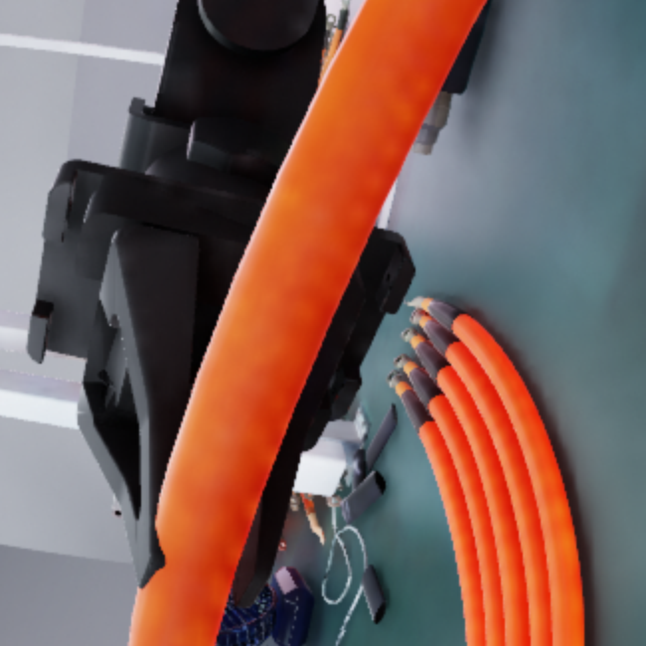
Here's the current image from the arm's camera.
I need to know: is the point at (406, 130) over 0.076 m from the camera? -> yes
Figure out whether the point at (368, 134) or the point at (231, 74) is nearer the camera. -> the point at (368, 134)
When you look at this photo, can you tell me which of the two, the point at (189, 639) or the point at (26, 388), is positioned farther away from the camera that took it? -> the point at (26, 388)
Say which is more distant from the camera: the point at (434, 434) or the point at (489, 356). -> the point at (434, 434)
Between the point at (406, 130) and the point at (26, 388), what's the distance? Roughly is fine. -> 0.67 m
